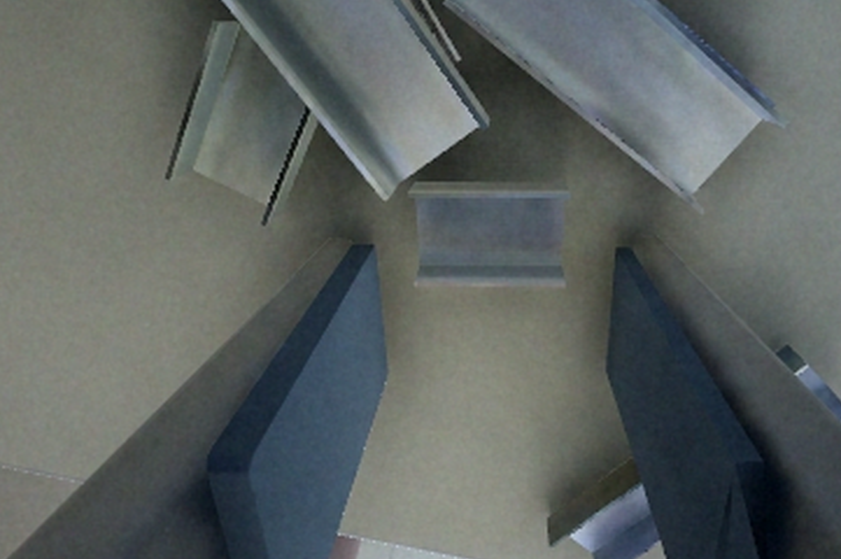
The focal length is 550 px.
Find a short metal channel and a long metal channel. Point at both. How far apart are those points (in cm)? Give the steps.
Short metal channel: pixel (481, 224), depth ≈ 7.5 cm
Long metal channel: pixel (383, 89), depth ≈ 5.6 cm
Gap across the image ≈ 1.5 cm
Depth gap = 7.5 − 5.6 = 1.9 cm
Total distance = √(gap across the image² + depth gap²) = √(1.5² + 1.9²) = 2.4 cm
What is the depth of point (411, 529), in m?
0.100
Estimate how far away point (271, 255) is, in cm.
7.8
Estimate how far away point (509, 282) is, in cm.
7.2
